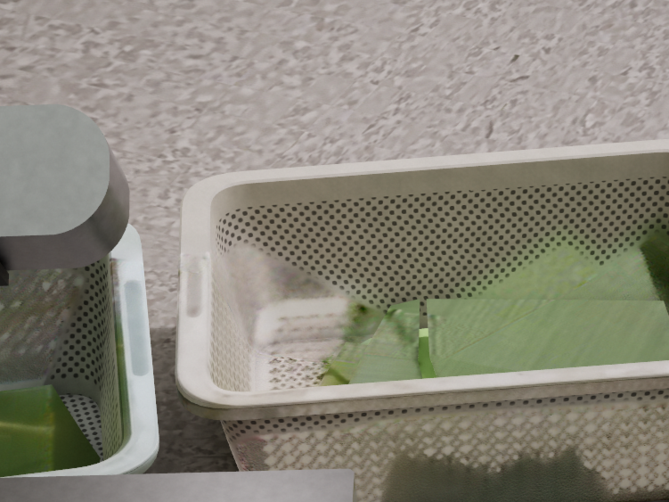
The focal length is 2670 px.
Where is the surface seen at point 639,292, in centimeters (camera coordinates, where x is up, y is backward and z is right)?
(-3.8, -241.5, 27.6)

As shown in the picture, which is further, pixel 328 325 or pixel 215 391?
pixel 328 325

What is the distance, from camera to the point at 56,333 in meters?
2.357

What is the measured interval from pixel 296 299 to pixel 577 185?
0.897 ft

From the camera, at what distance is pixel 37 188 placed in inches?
32.25

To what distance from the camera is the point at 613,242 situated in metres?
2.396

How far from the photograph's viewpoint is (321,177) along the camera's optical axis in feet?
7.754

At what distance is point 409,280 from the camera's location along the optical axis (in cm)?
240.7

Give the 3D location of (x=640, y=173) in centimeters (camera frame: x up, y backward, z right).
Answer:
(6.9, -236.8, 27.1)

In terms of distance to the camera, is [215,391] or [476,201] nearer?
[215,391]

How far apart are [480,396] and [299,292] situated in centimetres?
36.4

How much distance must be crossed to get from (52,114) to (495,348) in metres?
1.499

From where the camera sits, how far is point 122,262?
226.4 centimetres

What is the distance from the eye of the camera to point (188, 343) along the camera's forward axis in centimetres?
215.9

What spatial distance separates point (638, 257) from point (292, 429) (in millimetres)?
434

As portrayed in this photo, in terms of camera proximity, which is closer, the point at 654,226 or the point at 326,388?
the point at 326,388

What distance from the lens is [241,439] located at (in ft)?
7.011

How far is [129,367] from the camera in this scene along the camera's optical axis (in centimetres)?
213.4

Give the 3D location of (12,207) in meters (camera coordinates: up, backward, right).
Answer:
(0.013, -0.818, -0.099)

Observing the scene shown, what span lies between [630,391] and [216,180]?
458mm

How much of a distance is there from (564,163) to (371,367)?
25.1cm
